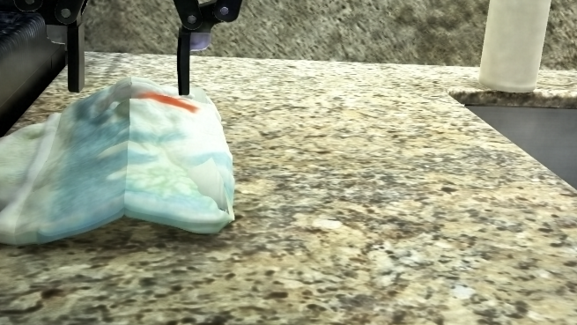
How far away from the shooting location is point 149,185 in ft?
1.219

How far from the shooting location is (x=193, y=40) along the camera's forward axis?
0.412m

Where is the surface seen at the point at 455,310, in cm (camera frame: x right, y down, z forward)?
(7.5, 6.7, 32.1)

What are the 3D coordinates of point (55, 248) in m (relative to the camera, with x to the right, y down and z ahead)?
(-0.115, 0.043, 0.356)

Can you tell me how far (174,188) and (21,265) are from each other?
0.270 ft

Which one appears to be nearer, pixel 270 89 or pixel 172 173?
pixel 172 173

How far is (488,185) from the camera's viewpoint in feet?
1.572

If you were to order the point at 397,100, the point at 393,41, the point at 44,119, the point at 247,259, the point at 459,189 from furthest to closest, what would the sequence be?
the point at 393,41 → the point at 397,100 → the point at 44,119 → the point at 459,189 → the point at 247,259

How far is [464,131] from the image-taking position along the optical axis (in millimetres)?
601

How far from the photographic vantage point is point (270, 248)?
1.212 feet

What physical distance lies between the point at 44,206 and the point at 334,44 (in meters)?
0.542

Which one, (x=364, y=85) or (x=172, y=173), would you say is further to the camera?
(x=364, y=85)

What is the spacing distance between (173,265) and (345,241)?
0.306 ft

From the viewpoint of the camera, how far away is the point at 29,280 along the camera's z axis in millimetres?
325

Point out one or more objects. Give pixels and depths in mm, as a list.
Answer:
- white soap bottle [510,18]: 729 mm

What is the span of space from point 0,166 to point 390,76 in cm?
47.4

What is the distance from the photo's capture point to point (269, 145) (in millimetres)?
532

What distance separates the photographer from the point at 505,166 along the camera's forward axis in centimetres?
51.9
